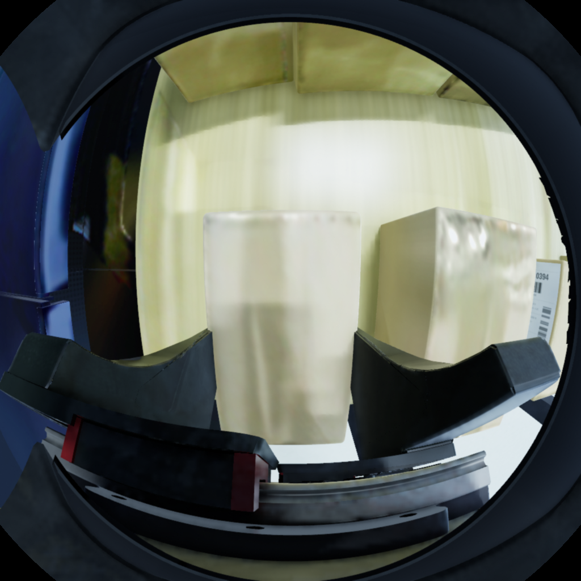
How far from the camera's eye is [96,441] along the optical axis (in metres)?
0.03

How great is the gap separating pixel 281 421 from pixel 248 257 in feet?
0.30

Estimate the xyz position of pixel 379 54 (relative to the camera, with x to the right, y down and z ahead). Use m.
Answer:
(0.065, -0.172, 0.123)

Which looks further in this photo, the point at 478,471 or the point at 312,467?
the point at 312,467

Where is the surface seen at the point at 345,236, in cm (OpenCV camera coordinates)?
(2.6, -2.5, 11.7)

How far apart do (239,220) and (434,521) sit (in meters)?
0.12

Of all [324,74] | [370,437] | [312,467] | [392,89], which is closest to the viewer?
[312,467]

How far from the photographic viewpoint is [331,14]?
0.34 inches

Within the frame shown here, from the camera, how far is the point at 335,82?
16.3 cm

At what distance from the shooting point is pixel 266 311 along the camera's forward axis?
12.3 cm

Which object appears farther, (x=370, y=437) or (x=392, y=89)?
(x=392, y=89)

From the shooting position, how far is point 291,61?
148mm

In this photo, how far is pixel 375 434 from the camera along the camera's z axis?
90 mm

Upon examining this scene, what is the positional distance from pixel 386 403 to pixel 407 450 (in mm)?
20

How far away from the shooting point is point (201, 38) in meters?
0.10

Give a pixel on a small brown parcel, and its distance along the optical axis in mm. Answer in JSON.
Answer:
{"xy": [268, 323], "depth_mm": 124}

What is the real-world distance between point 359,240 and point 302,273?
3.2 cm

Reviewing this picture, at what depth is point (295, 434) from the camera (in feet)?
0.45
